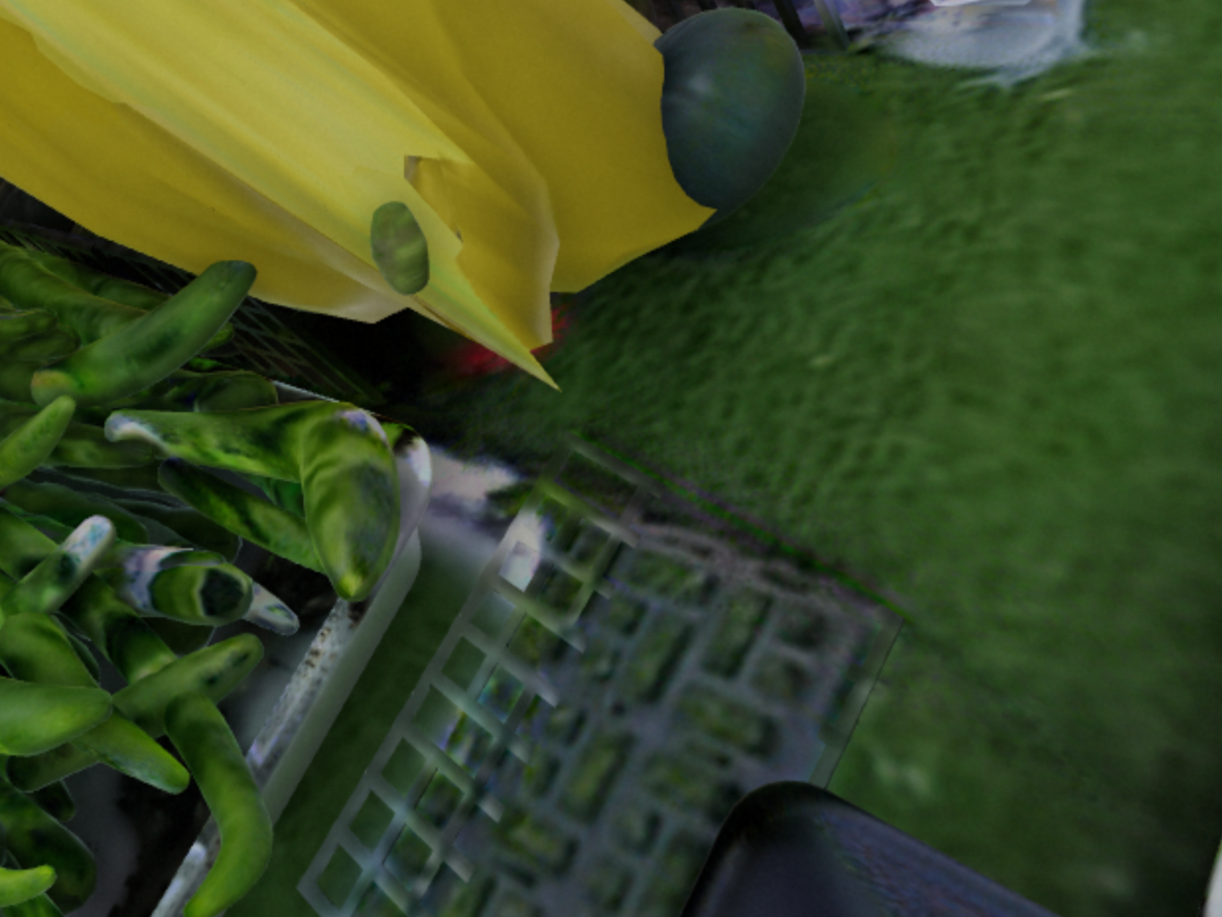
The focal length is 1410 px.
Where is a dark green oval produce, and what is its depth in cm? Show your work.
Location: (720, 156)
Edge pixels: (723, 7), (745, 202)
Size in pixels = sqrt((745 - 723)**2 + (202 - 7)**2) = 196 px
True size ~ 8.3 cm
Depth = focal length * true size / size in pixels = 1410 * 8.3 / 196 = 59.7 cm
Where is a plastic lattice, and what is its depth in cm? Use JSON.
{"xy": [507, 740], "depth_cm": 50.0}
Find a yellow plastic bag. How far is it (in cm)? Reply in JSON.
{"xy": [119, 40], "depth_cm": 46.7}
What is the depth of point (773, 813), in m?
0.385
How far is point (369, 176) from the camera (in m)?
0.479
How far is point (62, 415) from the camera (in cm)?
51.1
